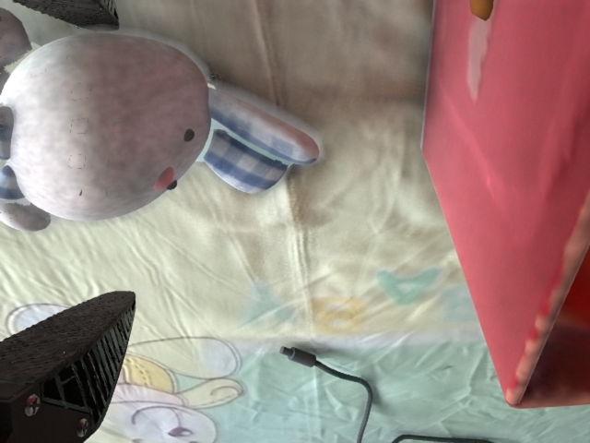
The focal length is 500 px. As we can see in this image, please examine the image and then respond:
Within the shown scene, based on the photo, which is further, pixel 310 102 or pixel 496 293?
pixel 310 102

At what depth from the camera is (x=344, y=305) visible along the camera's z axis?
0.32m

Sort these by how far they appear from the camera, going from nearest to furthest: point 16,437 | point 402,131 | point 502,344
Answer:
point 16,437
point 502,344
point 402,131

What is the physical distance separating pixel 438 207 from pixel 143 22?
0.545 ft

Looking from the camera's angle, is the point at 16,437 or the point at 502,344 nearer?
the point at 16,437

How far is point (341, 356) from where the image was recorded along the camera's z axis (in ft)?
1.19

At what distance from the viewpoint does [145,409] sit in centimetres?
41.2

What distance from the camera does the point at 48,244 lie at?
27.6 centimetres

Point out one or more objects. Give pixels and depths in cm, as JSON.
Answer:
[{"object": "dark charging cable", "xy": [307, 359], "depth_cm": 34.9}, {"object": "plush toy", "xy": [81, 153], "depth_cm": 15.0}]

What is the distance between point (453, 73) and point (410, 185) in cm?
8.8

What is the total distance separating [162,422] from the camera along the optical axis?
1.406 feet

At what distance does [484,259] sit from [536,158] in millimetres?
50

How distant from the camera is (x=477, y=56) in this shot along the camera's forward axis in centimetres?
14.4

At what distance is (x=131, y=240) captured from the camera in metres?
0.28

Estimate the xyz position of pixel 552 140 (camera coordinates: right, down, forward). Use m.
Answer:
(0.053, -0.017, 0.104)

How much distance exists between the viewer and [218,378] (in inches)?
15.00

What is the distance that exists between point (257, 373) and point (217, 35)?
0.26 meters

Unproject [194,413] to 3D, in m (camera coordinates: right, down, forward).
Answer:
(-0.083, 0.159, 0.418)
